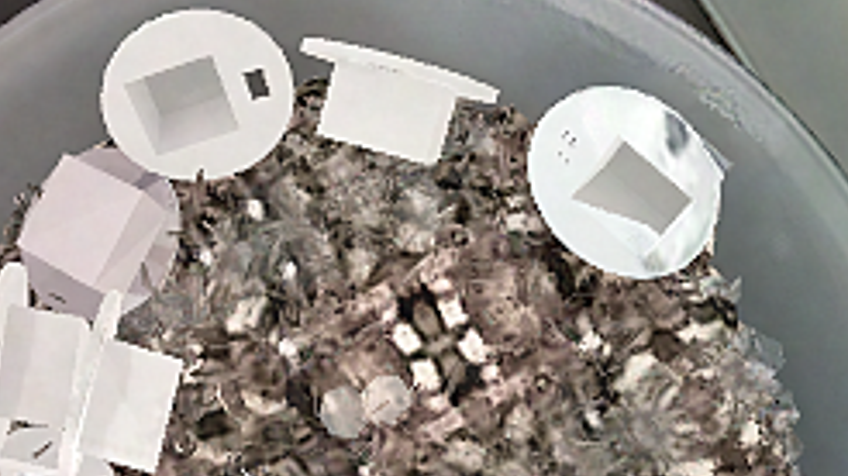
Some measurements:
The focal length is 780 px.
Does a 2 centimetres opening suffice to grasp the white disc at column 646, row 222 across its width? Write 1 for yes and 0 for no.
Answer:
0
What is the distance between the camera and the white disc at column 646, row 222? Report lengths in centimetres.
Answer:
Its depth is about 14.5 centimetres.
